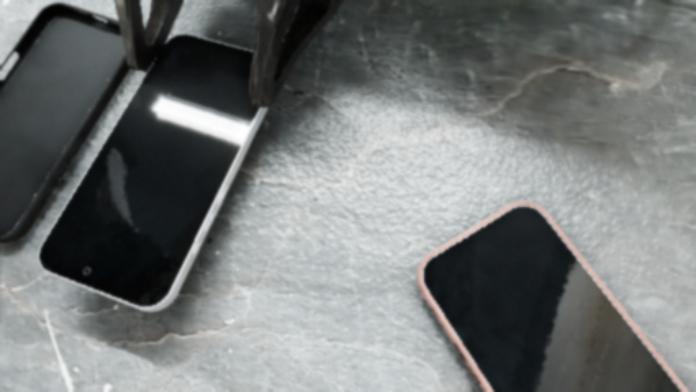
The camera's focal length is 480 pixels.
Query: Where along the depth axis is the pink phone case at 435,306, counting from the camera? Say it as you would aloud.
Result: two hundred twenty-nine millimetres
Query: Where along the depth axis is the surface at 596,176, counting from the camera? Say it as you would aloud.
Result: two hundred fifty-three millimetres
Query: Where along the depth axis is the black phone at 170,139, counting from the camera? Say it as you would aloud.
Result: two hundred forty-seven millimetres
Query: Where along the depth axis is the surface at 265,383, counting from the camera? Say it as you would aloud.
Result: two hundred thirty-seven millimetres
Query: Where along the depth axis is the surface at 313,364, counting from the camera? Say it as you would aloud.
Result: two hundred thirty-seven millimetres
